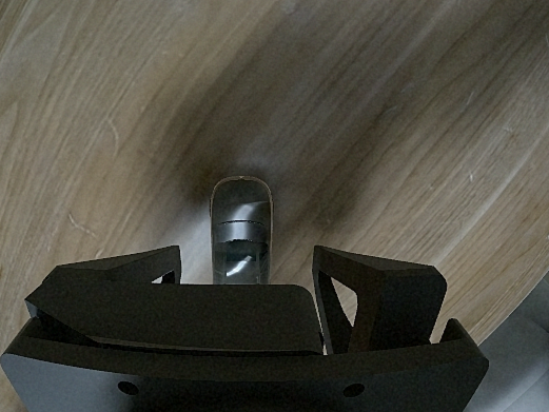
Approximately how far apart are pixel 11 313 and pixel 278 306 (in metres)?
0.235

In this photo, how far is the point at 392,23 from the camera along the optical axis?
145 mm

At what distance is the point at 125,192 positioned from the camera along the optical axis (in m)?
0.163

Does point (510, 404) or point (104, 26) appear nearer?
point (104, 26)

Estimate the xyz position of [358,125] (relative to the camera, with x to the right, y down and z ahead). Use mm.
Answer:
(43, -40, 162)

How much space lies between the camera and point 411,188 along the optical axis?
0.176 meters

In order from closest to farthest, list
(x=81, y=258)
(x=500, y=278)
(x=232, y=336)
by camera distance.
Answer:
1. (x=232, y=336)
2. (x=81, y=258)
3. (x=500, y=278)

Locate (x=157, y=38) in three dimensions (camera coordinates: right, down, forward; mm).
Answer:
(-55, -81, 139)

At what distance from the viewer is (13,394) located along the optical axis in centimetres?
21.5

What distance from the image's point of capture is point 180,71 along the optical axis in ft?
0.479

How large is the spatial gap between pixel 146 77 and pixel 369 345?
14.7 centimetres

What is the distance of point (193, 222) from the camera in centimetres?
17.2

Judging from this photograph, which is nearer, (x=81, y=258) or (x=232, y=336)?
(x=232, y=336)

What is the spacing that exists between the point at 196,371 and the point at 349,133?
0.458 feet

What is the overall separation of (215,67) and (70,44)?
79mm

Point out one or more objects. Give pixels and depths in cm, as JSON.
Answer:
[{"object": "dark grey toy car", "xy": [250, 219], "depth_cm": 15.7}]

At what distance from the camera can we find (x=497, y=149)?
0.564 feet

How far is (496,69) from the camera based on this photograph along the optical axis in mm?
155
